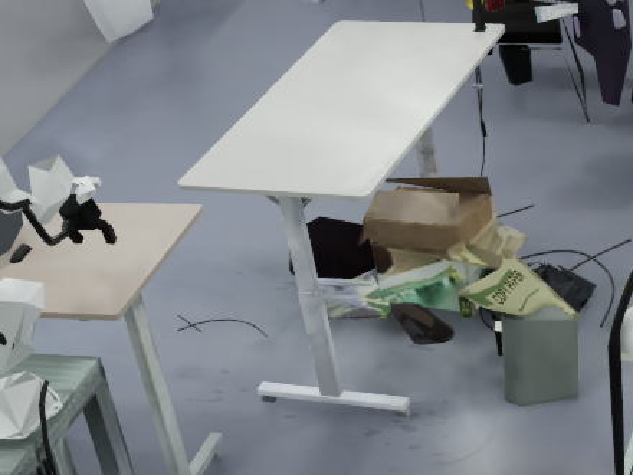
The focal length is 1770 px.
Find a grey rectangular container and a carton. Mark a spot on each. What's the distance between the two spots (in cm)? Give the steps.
Grey rectangular container: at (553, 333), depth ≈ 563.4 cm
Carton: at (474, 199), depth ≈ 613.3 cm
Offset in the image plane ≈ 51.6 cm
Depth offset = 613.3 - 563.4 = 49.9 cm
Distance = sqrt(offset in the image plane^2 + depth offset^2) = sqrt(51.6^2 + 49.9^2) = 71.8 cm
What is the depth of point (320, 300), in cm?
558.3
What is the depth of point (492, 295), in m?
5.65
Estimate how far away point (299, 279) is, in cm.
555.8
